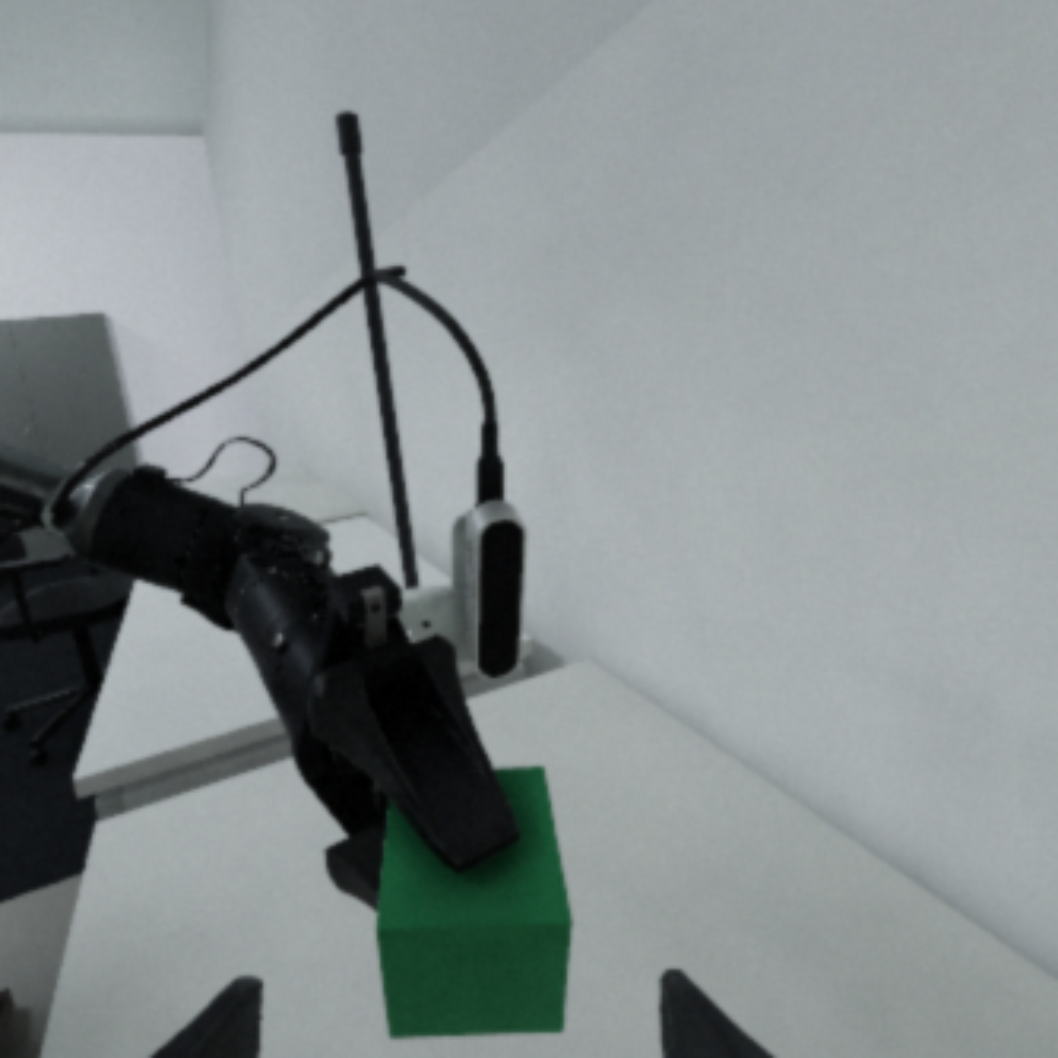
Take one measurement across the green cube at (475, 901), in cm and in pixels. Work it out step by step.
Physical span ≈ 5.0 cm
Endpoints: (377, 905), (566, 898)
Span in pixels = √((566 − 377)² + (905 − 898)²) = 189 px
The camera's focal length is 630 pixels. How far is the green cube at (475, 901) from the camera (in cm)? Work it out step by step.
Depth = focal length × physical span ÷ span in pixels = 630 × 5.0 ÷ 189 = 16.7 cm
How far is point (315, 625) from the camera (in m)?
0.267
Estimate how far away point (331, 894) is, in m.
0.519
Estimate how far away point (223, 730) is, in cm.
78.3
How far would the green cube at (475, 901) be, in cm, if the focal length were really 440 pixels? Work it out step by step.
Depth = focal length × physical span ÷ span in pixels = 440 × 5.0 ÷ 189 = 11.6 cm
